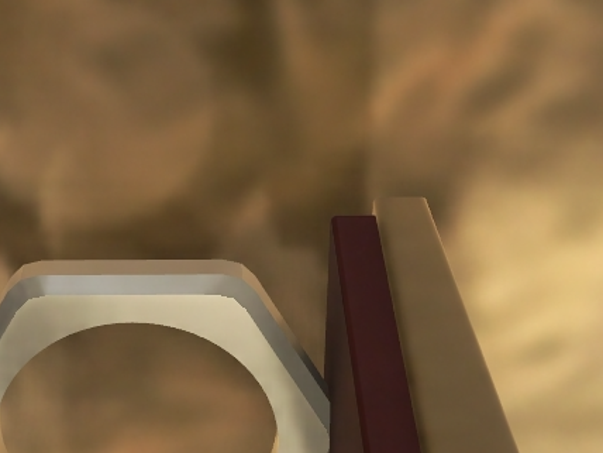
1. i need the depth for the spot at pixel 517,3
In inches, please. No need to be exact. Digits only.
5
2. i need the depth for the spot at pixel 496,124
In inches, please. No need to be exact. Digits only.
5
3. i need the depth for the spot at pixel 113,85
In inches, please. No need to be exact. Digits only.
5
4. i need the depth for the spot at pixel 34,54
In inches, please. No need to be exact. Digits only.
5
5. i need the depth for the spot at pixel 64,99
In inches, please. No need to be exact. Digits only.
5
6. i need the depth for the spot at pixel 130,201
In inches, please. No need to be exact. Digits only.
5
